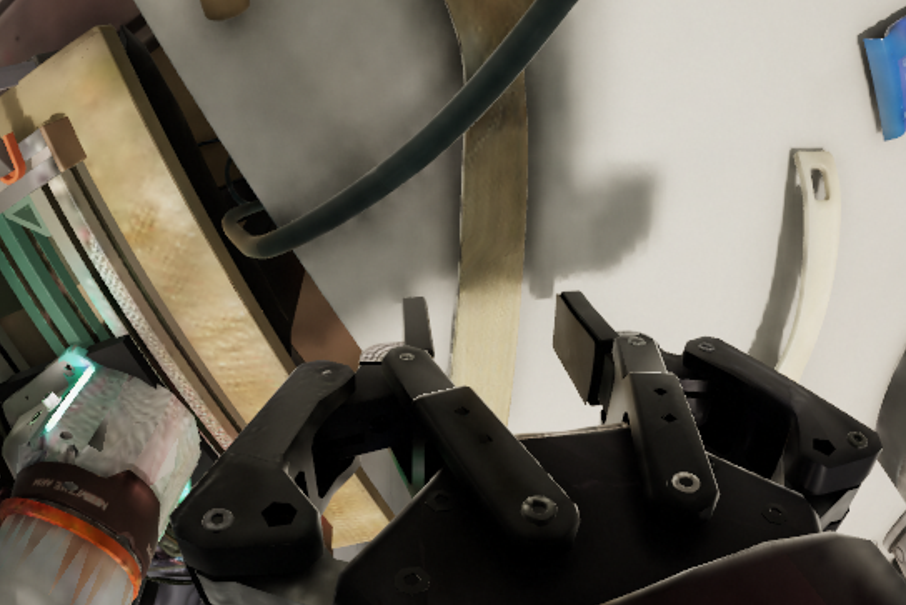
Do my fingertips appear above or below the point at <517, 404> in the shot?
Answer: Above.
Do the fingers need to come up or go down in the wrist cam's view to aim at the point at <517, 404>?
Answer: Down.
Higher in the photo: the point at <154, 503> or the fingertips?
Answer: The fingertips.
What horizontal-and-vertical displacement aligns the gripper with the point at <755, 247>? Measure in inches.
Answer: Right: 4.8 inches, up: 0.7 inches.
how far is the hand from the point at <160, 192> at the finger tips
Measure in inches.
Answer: 11.9 inches.
